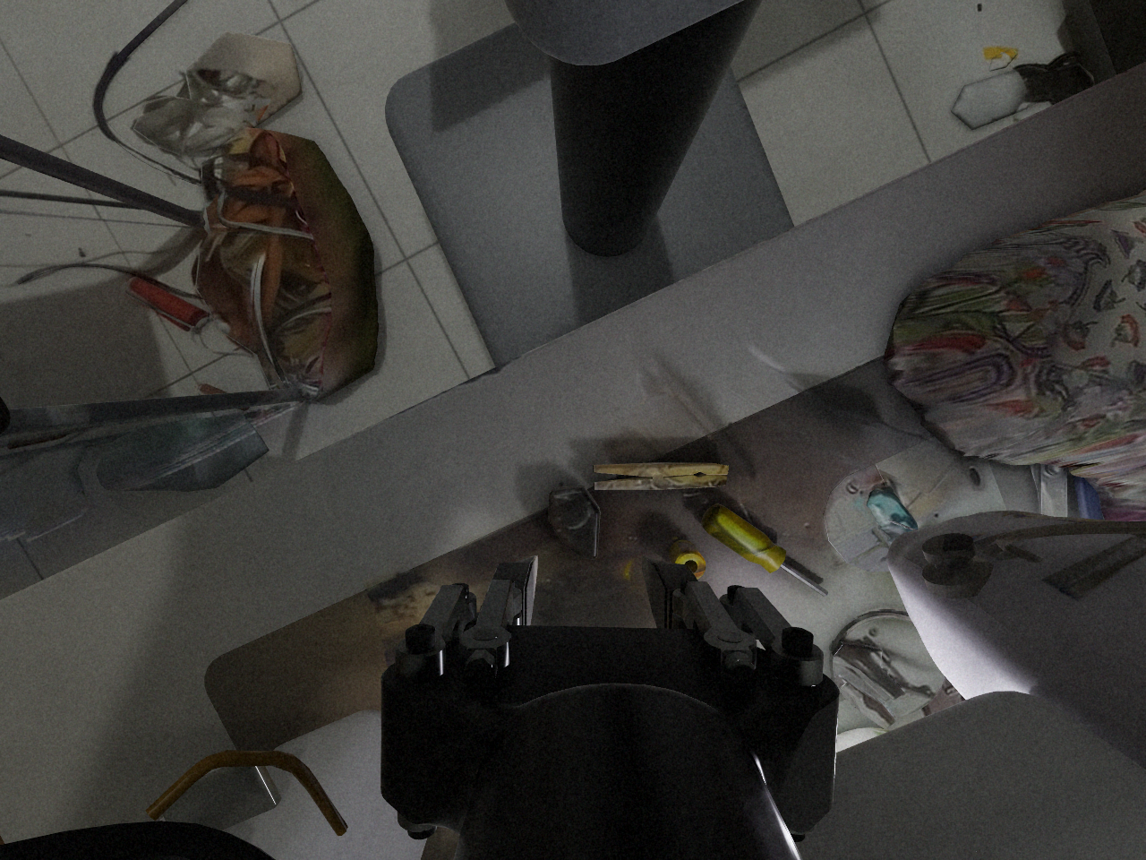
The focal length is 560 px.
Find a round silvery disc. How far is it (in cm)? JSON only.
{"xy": [911, 666], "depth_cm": 32.8}
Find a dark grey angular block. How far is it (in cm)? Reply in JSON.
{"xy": [577, 509], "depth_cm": 31.2}
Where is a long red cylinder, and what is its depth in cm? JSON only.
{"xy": [195, 315], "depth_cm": 103.0}
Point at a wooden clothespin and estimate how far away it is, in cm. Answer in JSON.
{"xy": [684, 474], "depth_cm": 31.2}
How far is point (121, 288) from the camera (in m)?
1.060
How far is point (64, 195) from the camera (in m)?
1.044
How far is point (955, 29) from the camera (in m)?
1.010
